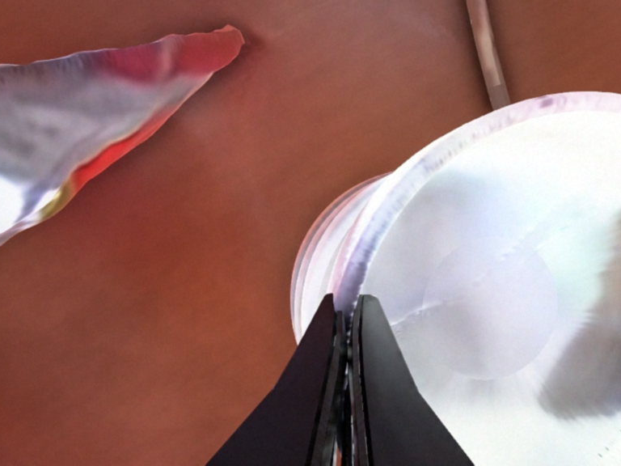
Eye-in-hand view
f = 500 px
Straight-line distance, gripper fingertips to the plastic snack bag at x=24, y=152? Use cm.
Answer:
about 12.8 cm
